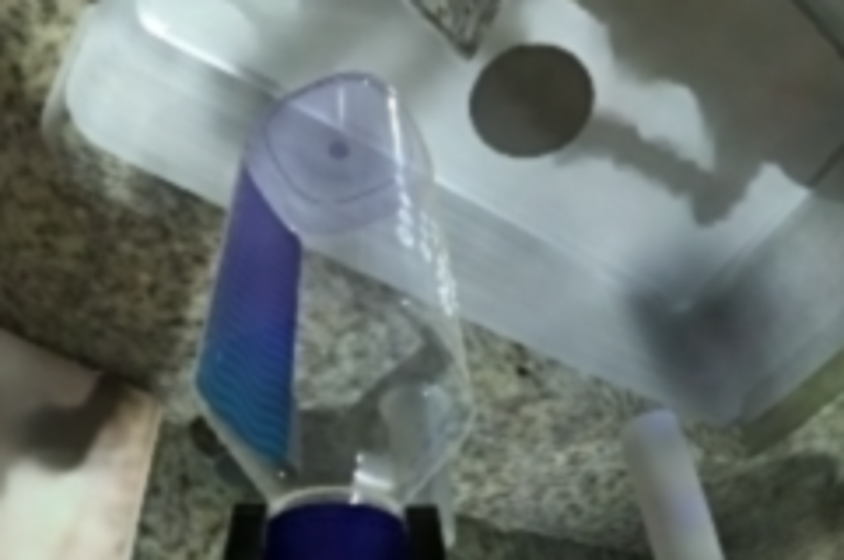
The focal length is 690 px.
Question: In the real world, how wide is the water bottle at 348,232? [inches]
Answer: 2.6 inches

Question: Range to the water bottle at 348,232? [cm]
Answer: 16.6 centimeters

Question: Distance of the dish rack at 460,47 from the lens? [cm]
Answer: 34.6 centimeters

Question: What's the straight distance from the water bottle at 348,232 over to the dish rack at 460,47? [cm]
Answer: 20.6 centimeters

